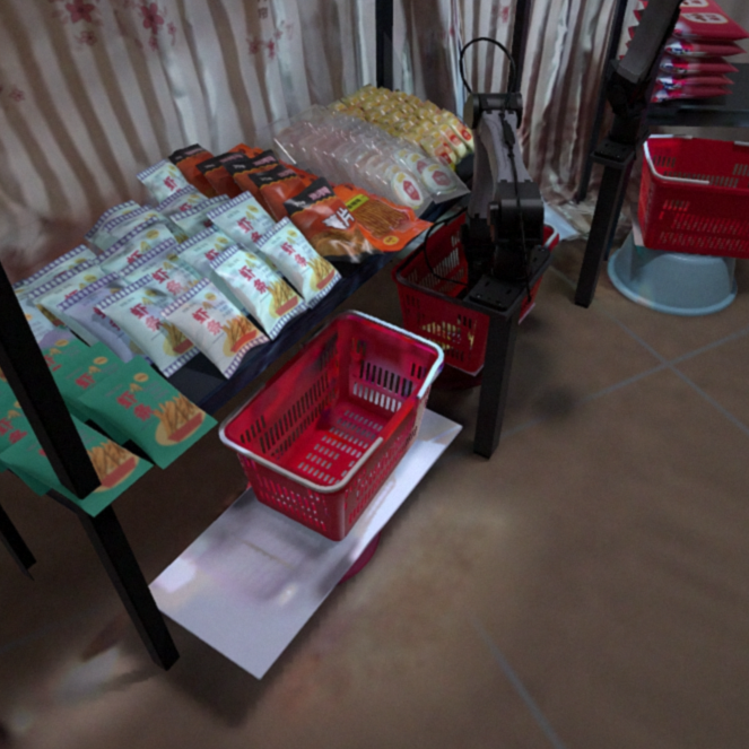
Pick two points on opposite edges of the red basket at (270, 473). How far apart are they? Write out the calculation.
Actual span ≈ 28.0 cm
Edge pixels: (276, 371), (400, 460)
Span in pixels = √((400 − 276)² + (460 − 371)²) = 153 px
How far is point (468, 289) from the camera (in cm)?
154.6
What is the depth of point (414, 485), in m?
1.31
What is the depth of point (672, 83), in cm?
175.8
